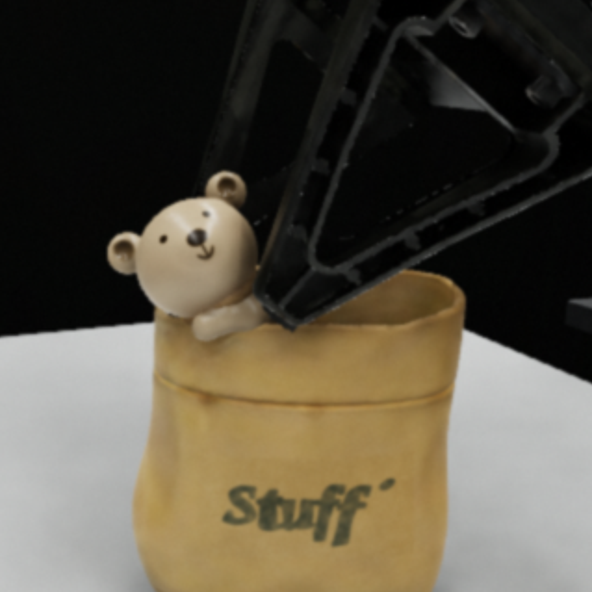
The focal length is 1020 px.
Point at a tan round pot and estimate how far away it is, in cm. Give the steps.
Position in the image: (318, 425)
Opposite edges: (152, 397), (452, 397)
Size in pixels = 452 − 152 = 300 px
True size ≈ 7.0 cm
Depth = focal length × true size / size in pixels = 1020 × 7.0 / 300 = 23.8 cm
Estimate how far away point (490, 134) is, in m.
2.07
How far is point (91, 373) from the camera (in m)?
0.46
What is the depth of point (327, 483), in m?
0.23
